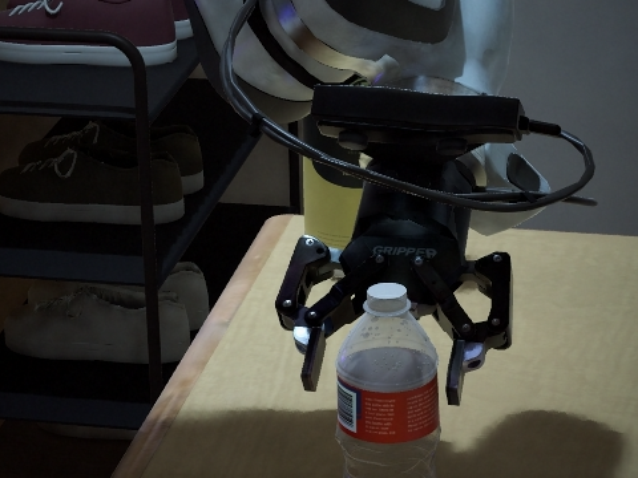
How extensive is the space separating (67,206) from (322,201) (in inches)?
47.95

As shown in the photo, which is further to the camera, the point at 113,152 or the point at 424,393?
the point at 113,152

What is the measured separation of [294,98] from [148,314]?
134.2 centimetres

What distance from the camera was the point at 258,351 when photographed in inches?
76.43

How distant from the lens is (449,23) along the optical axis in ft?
5.470

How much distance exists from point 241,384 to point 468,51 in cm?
35.5

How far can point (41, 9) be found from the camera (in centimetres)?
313.7

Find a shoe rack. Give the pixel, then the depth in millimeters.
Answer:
(190, 237), 3176 millimeters

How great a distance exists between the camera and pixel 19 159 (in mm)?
3342

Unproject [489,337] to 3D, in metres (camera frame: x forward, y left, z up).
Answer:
(1.584, -0.108, -0.063)

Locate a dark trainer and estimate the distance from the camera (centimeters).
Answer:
(96, 193), 320.3 centimeters

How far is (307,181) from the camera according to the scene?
205.1 centimetres

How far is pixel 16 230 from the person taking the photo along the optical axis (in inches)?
126.09

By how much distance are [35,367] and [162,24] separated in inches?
19.75

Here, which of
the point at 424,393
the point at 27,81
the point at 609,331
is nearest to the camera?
the point at 424,393

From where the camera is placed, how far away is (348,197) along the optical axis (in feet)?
6.659

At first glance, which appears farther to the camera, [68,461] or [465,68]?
[68,461]

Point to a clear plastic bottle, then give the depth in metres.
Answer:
(400, 359), 1.538 metres

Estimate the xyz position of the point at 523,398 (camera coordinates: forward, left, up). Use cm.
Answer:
(185.5, -15.1, -11.9)

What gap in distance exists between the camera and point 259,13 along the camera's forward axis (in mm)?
1673
